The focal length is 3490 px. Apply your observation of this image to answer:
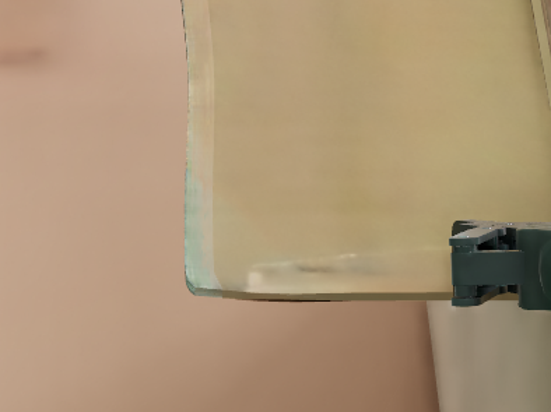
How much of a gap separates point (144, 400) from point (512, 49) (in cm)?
61.3

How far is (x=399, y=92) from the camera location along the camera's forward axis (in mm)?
1311

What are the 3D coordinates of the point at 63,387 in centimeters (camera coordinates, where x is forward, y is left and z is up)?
(189.9, 11.5, -9.9)

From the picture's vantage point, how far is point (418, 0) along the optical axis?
1.34 meters

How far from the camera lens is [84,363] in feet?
6.26

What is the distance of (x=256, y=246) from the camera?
1.27 m

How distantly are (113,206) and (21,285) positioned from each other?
0.07 metres

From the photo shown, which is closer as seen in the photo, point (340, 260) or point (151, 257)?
point (340, 260)

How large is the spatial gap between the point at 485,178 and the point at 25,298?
0.68 metres

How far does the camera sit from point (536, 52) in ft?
4.35

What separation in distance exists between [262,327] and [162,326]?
5.5 cm

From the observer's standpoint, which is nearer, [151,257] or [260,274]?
[260,274]

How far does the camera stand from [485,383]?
1.63 metres

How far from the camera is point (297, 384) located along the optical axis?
1.90 metres

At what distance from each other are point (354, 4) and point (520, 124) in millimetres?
81

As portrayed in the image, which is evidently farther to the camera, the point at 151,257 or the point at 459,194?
the point at 151,257

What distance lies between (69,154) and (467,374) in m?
0.36

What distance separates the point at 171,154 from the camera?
1983 mm

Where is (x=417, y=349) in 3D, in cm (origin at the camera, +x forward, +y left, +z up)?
(191.2, -7.8, -7.9)

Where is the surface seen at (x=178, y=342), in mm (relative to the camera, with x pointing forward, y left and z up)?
(1914, 53, -75)

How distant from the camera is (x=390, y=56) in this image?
4.331ft
